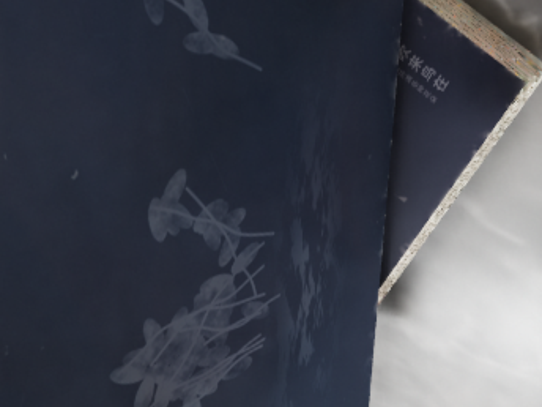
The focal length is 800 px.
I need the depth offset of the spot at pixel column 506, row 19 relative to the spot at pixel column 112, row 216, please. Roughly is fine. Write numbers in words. Three centimetres.
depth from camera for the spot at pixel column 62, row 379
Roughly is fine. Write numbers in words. Eleven centimetres.
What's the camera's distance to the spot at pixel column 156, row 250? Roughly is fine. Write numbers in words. Twelve centimetres.
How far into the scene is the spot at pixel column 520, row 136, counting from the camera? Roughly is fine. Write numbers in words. Fifteen centimetres.
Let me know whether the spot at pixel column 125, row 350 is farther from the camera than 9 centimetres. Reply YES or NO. YES.
